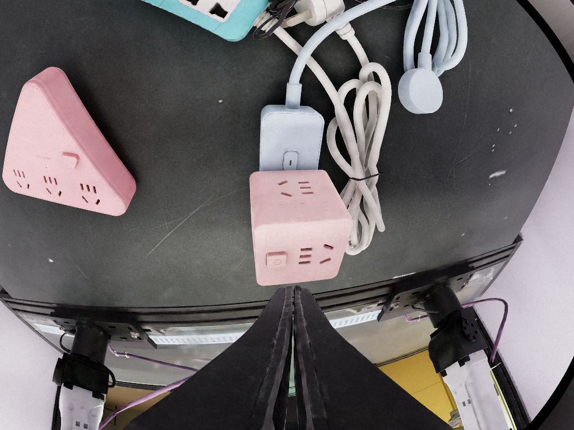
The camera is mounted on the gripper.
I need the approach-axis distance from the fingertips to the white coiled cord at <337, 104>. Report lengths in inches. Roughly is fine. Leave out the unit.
4
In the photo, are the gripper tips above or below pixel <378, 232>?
below
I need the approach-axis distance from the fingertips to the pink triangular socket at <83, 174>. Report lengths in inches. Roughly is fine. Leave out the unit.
3
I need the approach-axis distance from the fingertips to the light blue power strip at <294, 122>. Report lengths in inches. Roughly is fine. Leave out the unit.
4
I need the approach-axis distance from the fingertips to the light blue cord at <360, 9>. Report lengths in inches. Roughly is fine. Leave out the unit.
3
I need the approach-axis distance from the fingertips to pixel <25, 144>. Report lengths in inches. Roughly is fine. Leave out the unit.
2
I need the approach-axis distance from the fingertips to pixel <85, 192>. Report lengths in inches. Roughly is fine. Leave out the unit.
3
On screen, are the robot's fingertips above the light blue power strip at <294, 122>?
no
